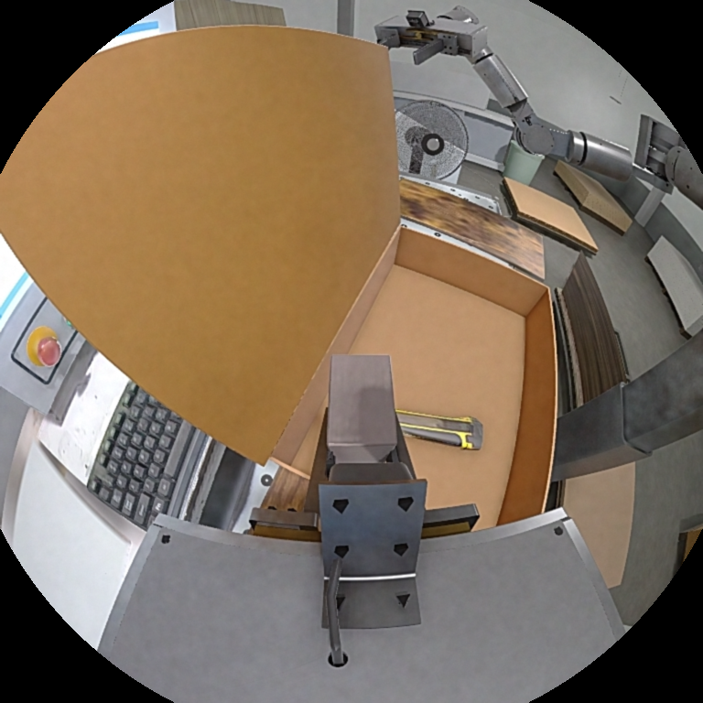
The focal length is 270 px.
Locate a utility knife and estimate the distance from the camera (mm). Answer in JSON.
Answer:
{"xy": [457, 436], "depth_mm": 284}

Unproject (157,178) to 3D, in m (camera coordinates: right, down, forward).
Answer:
(-0.074, -0.067, 0.070)

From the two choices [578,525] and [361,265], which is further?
[578,525]

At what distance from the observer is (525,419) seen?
0.955 feet

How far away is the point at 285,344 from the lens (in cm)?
19.0

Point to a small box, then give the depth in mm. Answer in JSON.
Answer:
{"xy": [371, 418], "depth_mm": 129}

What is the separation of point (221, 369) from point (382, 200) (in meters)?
0.26

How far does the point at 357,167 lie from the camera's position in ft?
0.67

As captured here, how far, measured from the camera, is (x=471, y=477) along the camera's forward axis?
27.5 cm

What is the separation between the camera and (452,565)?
6.3 centimetres

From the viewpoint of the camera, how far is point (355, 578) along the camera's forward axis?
0.06 m

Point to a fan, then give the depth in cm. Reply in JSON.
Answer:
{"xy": [439, 131], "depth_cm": 89.7}

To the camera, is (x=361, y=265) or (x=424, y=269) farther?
(x=424, y=269)

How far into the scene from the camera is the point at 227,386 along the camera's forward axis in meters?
0.14

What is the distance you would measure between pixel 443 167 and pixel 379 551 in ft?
4.73

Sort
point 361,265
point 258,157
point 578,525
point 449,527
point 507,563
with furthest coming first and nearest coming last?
point 578,525 → point 361,265 → point 258,157 → point 449,527 → point 507,563

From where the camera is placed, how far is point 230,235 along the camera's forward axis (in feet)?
0.38

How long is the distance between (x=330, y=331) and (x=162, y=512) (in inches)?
10.66

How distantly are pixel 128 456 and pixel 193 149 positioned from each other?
0.31 meters

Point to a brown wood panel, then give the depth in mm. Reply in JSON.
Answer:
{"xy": [425, 207], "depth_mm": 749}

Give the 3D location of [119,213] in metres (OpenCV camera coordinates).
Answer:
(-0.082, -0.049, 0.062)
